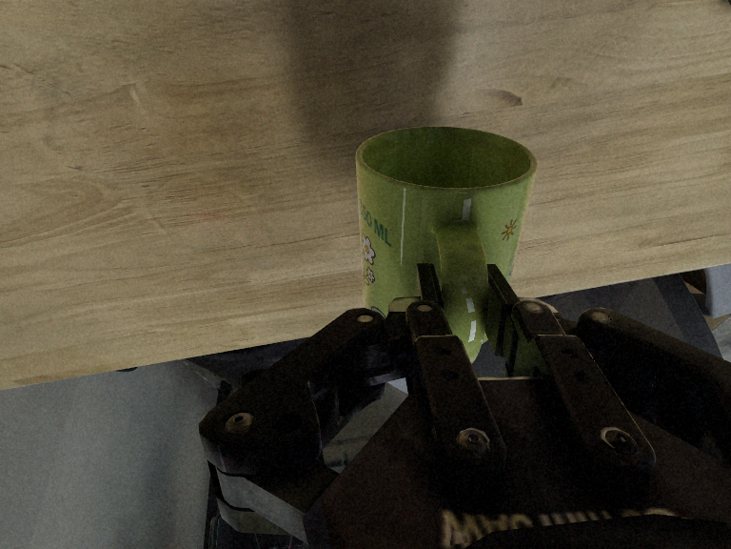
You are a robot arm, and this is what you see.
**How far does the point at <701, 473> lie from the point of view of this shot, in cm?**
roughly 6.8 cm

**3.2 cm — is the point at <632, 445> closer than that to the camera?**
no

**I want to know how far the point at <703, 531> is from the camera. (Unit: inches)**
roughly 1.3 in

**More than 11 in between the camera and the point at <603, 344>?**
no

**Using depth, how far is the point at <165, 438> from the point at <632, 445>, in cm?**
roughly 190.0 cm

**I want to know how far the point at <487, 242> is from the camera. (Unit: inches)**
roughly 6.6 in

